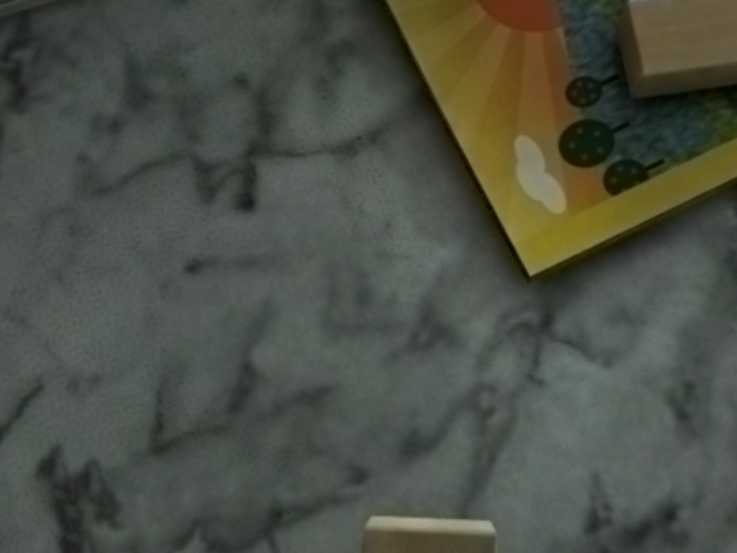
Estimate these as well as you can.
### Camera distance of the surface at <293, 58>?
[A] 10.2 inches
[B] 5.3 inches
A

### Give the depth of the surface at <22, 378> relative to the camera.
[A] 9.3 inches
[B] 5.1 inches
A

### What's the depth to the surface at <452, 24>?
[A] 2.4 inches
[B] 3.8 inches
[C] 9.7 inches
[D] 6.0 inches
C

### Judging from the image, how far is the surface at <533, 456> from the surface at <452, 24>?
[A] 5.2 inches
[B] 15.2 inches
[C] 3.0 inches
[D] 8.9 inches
A

